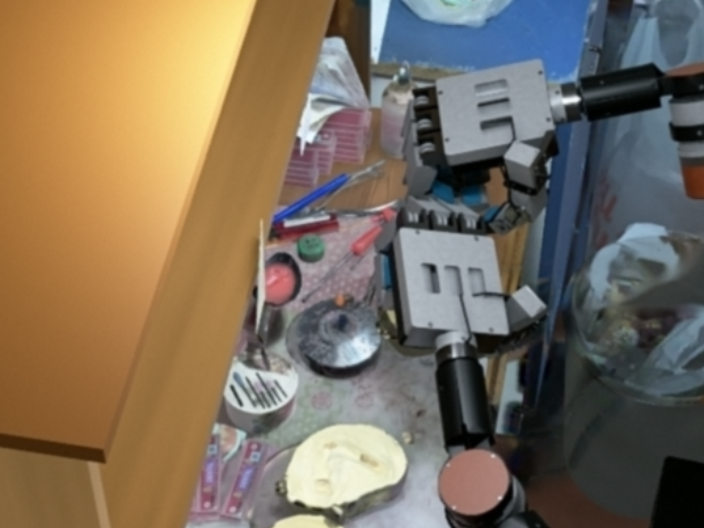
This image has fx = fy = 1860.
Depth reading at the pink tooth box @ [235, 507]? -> 187 cm.
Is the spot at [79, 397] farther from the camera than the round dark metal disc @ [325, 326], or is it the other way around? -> The round dark metal disc @ [325, 326].
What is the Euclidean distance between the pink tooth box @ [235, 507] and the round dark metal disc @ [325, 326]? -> 23 cm.
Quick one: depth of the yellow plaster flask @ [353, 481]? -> 186 cm.
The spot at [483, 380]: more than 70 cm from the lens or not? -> Yes.
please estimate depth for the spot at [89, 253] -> 136 cm.
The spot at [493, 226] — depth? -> 193 cm.
